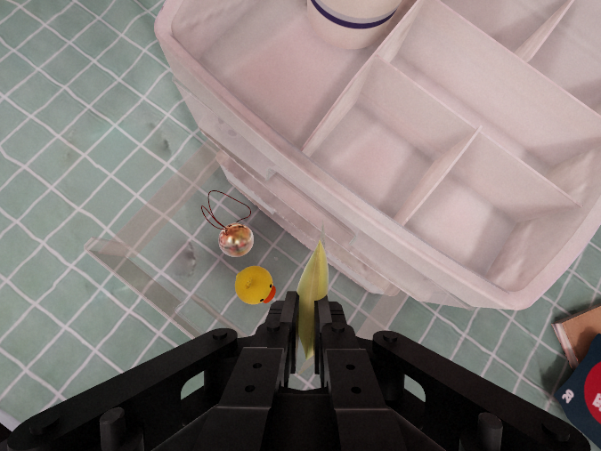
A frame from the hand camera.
Operator: How far into the scene is the spot at column 253, row 391, counting from the camera? Tell me briefly.
Robot: About 7.4cm.
Operator: Farther one, the round yellow rubber chick at column 260, row 289 or the yellow candy packet at column 315, row 272? Tell me briefly.
Robot: the round yellow rubber chick
Operator: Hey, which is nearer the camera, the spot at column 452, row 188 or the shiny round bell at column 232, row 234? Answer in a sentence.
Robot: That's the spot at column 452, row 188.
Operator: From this vantage point, how far off is the spot at column 457, row 184? Answer in a sentence.
Robot: The spot at column 457, row 184 sits about 17.0cm away.
Operator: is the spot at column 214, row 88 closer than 31cm to the camera
Robot: yes
Operator: quick check: the spot at column 136, row 394 or the spot at column 223, row 44 closer to cam? Answer in a sentence.
Robot: That's the spot at column 136, row 394.
Operator: What's the depth to the spot at column 5, row 410? Answer in a sentence.
Robot: The depth is 30.5cm.
Operator: I'd like to know the distance between the yellow candy packet at column 315, row 272 and the round yellow rubber chick at column 260, row 289. Tell me briefly.
Robot: Close to 10.7cm.
